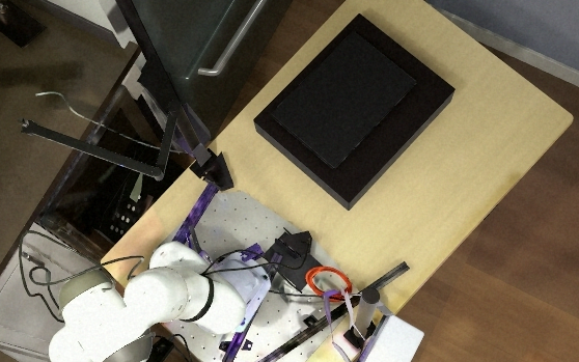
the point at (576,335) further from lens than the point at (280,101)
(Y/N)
Y.

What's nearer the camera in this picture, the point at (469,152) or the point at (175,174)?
The point at (469,152).

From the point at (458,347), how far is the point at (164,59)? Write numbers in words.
One hundred forty-nine centimetres.

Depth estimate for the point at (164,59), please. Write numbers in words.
Two hundred fifty-seven centimetres.

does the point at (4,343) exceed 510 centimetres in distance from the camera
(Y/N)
N.

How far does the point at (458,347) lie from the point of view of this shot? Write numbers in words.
Three hundred four centimetres.

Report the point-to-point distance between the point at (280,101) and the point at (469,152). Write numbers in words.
Fifty-five centimetres.

